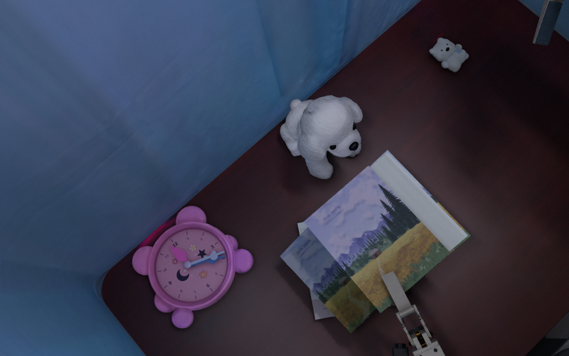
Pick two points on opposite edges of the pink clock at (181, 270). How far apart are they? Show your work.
True size ≈ 17.8 cm
Edges: (154, 298), (221, 231)
Size in pixels = √((221 - 154)² + (298 - 231)²) = 95 px
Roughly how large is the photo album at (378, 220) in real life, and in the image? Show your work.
True size ≈ 18.8 cm
Edges: (347, 184), (425, 274)
Size in pixels = √((425 - 347)² + (274 - 184)²) = 119 px
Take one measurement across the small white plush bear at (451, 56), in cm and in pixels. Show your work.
True size ≈ 6.8 cm
Edges: (435, 44), (461, 63)
Size in pixels = √((461 - 435)² + (63 - 44)²) = 32 px
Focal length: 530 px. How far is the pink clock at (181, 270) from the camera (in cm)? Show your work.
Depth = focal length × true size / size in pixels = 530 × 17.8 / 95 = 99.3 cm
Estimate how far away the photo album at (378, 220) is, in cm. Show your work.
Depth = focal length × true size / size in pixels = 530 × 18.8 / 119 = 83.7 cm
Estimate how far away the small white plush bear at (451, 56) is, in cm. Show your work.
Depth = focal length × true size / size in pixels = 530 × 6.8 / 32 = 112.6 cm
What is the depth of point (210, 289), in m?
1.008
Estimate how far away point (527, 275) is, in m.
0.982
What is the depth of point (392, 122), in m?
1.086
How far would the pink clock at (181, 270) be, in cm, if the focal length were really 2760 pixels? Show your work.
Depth = focal length × true size / size in pixels = 2760 × 17.8 / 95 = 517.1 cm
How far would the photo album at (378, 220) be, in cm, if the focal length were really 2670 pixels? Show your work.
Depth = focal length × true size / size in pixels = 2670 × 18.8 / 119 = 421.8 cm
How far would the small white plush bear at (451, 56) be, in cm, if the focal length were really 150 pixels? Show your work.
Depth = focal length × true size / size in pixels = 150 × 6.8 / 32 = 31.9 cm
